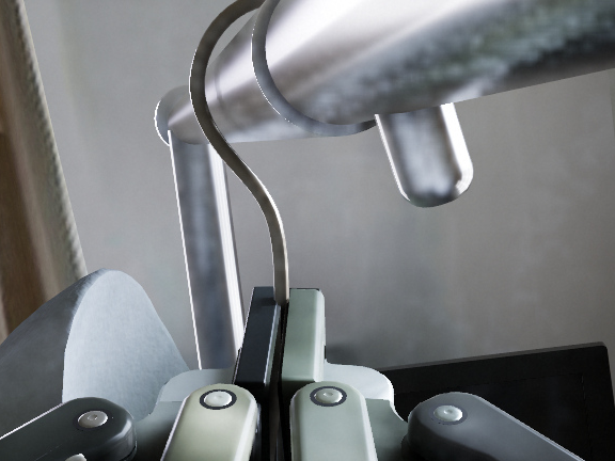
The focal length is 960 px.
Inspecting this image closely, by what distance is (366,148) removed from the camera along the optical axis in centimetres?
196.9

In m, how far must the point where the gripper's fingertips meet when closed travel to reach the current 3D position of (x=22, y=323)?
0.055

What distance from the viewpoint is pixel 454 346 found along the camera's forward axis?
2.034 metres

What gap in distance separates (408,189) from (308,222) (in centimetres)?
185.3

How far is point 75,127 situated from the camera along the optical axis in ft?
6.064

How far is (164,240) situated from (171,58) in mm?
358

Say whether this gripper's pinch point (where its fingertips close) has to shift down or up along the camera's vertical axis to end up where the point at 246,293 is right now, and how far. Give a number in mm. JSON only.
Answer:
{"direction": "down", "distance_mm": 107}

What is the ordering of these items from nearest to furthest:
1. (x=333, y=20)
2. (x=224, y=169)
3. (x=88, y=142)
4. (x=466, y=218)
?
1. (x=333, y=20)
2. (x=224, y=169)
3. (x=88, y=142)
4. (x=466, y=218)

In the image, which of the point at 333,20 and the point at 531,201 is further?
the point at 531,201

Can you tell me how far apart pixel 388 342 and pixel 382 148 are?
40.4cm

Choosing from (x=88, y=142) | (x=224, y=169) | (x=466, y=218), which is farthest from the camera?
(x=466, y=218)

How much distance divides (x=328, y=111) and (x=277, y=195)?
182.9cm

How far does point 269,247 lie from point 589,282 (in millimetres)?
718

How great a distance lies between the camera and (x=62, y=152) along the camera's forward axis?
72.68 inches

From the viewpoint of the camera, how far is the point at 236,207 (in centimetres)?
192.1

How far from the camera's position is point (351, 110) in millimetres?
102

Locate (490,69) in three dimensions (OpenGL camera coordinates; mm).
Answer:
(11, 10, -60)

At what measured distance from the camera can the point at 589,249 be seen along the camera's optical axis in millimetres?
2086

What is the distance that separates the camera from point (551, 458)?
0.436 ft

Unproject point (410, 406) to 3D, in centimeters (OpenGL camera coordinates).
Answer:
(16.7, -28.4, -154.5)

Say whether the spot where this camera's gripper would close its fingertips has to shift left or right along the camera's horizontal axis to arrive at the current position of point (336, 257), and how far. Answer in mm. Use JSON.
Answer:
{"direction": "right", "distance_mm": 65}

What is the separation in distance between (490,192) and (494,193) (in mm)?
10

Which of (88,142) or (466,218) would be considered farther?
(466,218)

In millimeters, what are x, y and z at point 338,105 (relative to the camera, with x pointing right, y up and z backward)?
(3, 13, -102)

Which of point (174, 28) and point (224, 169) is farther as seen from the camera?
point (174, 28)

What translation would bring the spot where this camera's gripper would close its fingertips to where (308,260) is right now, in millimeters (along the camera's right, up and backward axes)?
(5, -41, -1763)

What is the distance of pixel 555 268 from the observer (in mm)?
2072
